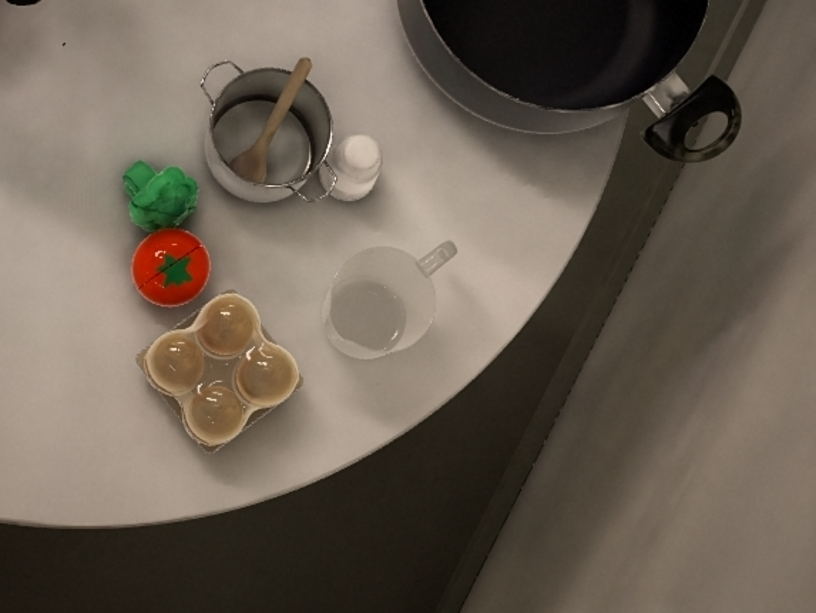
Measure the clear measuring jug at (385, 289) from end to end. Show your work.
True size ~ 9.3 cm
Edges: (361, 359), (400, 249)
Size in the image = sqrt((400 - 361)**2 + (359 - 249)**2) = 117 px
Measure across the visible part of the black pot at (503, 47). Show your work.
True size ~ 22.6 cm
Edges: (410, 45), (693, 45)
Size in the image = 693 - 410 = 283 px
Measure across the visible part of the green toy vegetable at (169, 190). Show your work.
True size ~ 5.2 cm
Edges: (132, 199), (197, 185)
Size in the image = sqrt((197 - 132)**2 + (199 - 185)**2) = 66 px
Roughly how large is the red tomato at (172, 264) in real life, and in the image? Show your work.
True size ~ 6.1 cm
Edges: (142, 295), (198, 239)
Size in the image = sqrt((198 - 142)**2 + (295 - 239)**2) = 79 px
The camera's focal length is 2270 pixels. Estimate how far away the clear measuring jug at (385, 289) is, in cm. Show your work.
Distance from the camera = focal length * true size / size in the image = 2270 * 9.3 / 117 = 180.4 cm
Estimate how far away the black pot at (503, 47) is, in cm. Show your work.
Distance from the camera = focal length * true size / size in the image = 2270 * 22.6 / 283 = 181.3 cm
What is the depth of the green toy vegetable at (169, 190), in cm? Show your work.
Distance from the camera = focal length * true size / size in the image = 2270 * 5.2 / 66 = 178.8 cm
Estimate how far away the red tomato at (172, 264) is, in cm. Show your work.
Distance from the camera = focal length * true size / size in the image = 2270 * 6.1 / 79 = 175.3 cm
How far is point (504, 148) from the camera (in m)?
1.850
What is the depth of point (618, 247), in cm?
264.9
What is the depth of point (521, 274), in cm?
183.3
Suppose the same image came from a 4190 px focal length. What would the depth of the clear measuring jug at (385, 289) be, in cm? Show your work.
Distance from the camera = focal length * true size / size in the image = 4190 * 9.3 / 117 = 333.1 cm
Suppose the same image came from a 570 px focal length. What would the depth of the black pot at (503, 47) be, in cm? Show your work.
Distance from the camera = focal length * true size / size in the image = 570 * 22.6 / 283 = 45.5 cm
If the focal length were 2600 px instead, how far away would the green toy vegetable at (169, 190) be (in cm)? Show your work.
Distance from the camera = focal length * true size / size in the image = 2600 * 5.2 / 66 = 204.8 cm
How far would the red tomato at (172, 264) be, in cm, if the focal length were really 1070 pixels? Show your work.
Distance from the camera = focal length * true size / size in the image = 1070 * 6.1 / 79 = 82.6 cm
